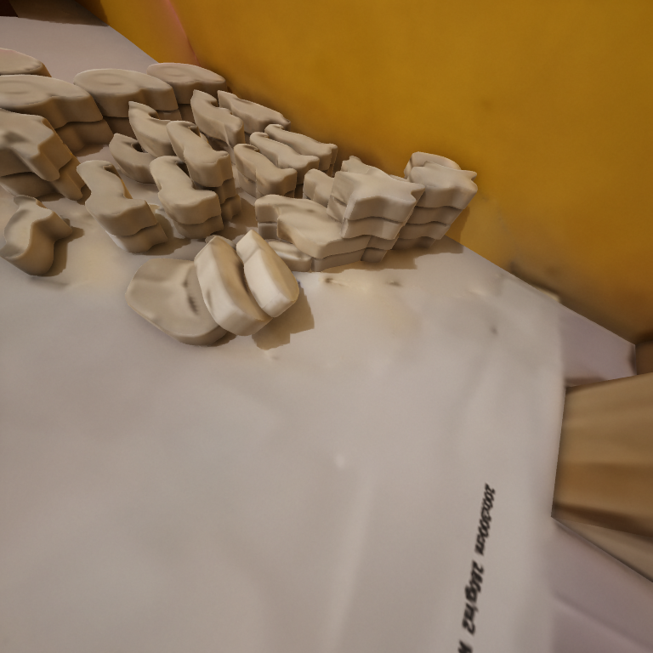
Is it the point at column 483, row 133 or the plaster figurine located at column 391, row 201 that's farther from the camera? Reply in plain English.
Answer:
Of the pair the point at column 483, row 133 and the plaster figurine located at column 391, row 201, the one farther out is the point at column 483, row 133.
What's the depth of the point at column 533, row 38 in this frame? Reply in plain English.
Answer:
The distance from the camera to the point at column 533, row 38 is 173 millimeters.
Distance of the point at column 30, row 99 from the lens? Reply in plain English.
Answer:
Looking through the camera, the point at column 30, row 99 is about 194 millimeters away.
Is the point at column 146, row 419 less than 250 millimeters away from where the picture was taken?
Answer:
Yes.
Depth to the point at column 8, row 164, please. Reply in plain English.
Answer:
From where the picture was taken, the point at column 8, row 164 is about 174 millimeters away.
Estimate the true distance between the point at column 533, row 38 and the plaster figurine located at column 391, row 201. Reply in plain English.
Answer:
Going straight from the point at column 533, row 38 to the plaster figurine located at column 391, row 201 covers 167 millimeters.
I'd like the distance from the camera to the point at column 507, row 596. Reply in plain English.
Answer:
The point at column 507, row 596 has a depth from the camera of 140 millimeters.
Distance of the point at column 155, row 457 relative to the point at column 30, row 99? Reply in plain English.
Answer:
The point at column 30, row 99 and the point at column 155, row 457 are 324 millimeters apart.
